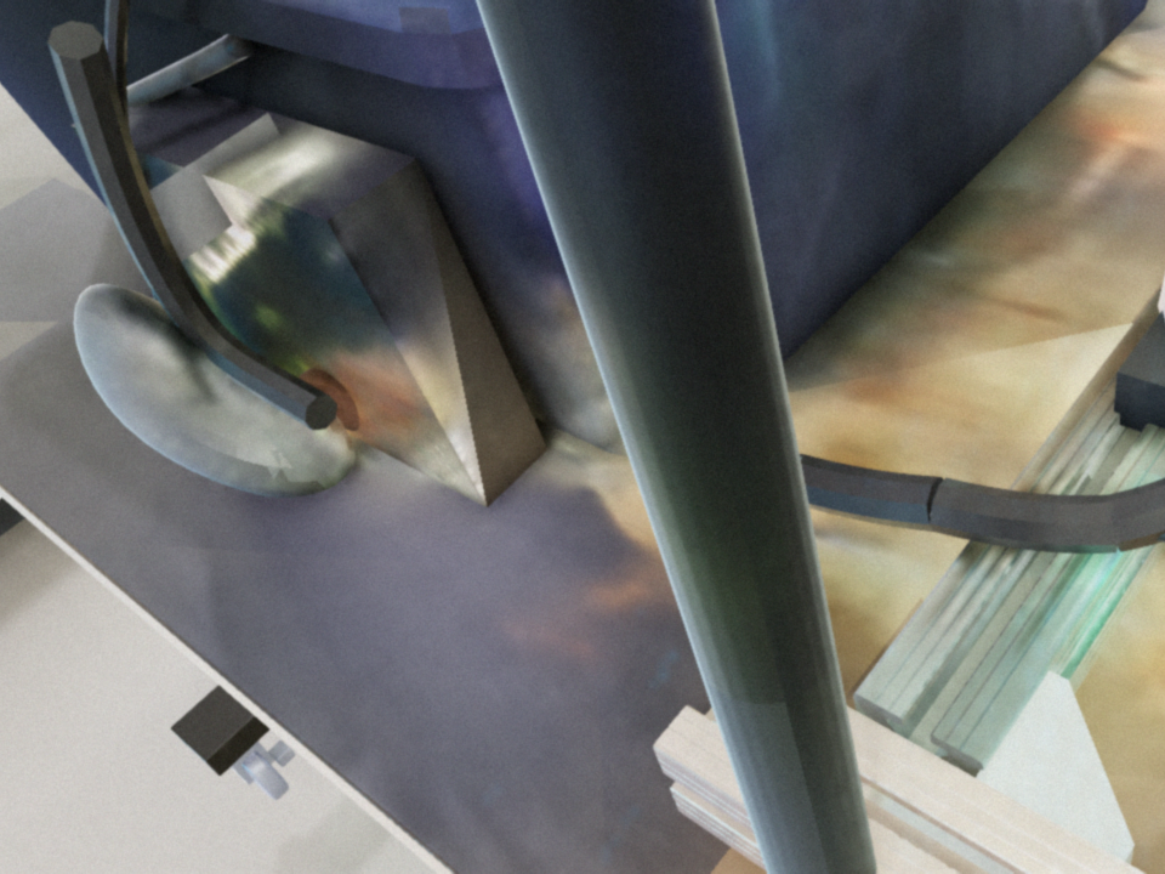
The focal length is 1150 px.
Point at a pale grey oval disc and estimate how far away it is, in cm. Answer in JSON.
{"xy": [176, 402], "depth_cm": 37.5}
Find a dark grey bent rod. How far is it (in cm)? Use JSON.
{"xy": [97, 107], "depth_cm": 28.6}
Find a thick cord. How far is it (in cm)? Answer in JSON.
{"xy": [892, 506], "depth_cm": 33.1}
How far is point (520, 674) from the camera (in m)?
0.373
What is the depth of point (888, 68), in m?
0.427
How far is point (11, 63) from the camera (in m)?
0.546
